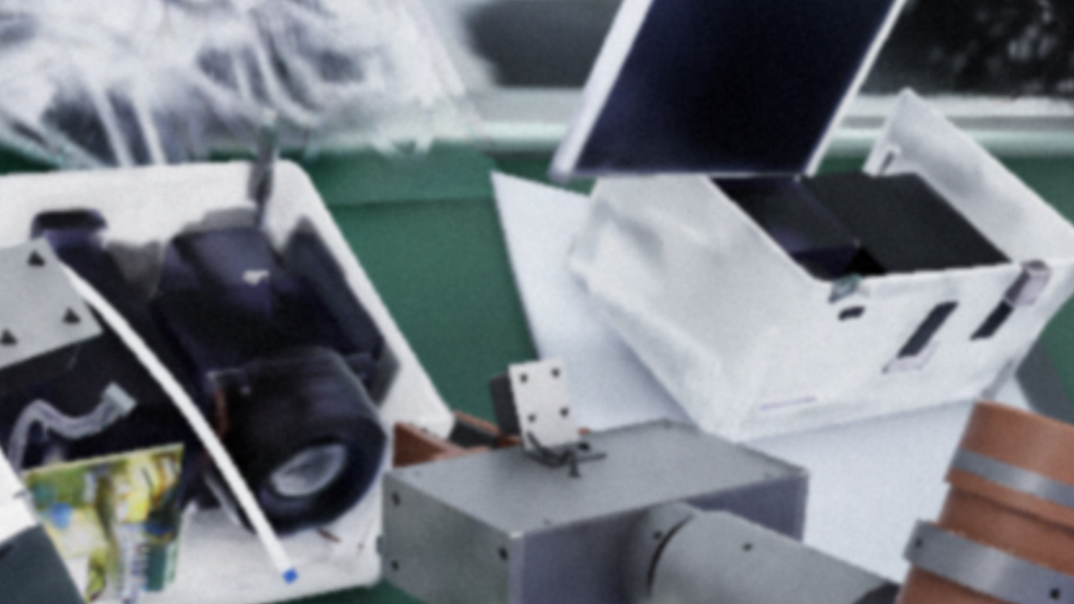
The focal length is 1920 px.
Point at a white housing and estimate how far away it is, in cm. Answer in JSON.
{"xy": [912, 251], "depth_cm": 106.7}
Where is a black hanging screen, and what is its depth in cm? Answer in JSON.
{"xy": [680, 83], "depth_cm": 61.6}
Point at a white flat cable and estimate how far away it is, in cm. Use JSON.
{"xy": [231, 468], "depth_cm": 80.1}
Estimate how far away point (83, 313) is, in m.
0.426
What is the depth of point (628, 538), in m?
0.699
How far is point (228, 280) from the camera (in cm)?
88.3
